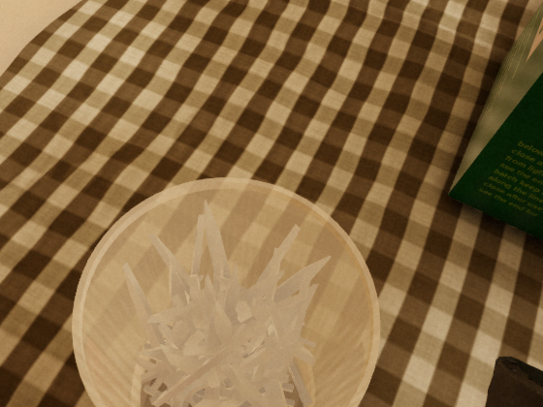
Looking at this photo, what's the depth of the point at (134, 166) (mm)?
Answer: Approximately 232mm.
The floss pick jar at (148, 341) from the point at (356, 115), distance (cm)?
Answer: Somewhere around 17.4cm.
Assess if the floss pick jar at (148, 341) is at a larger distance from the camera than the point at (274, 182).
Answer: No
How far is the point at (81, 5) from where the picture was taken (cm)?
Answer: I'd say 28.8cm.
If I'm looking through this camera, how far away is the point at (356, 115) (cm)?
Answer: Depth: 25.4cm.
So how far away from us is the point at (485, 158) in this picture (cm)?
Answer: I'd say 20.4cm.
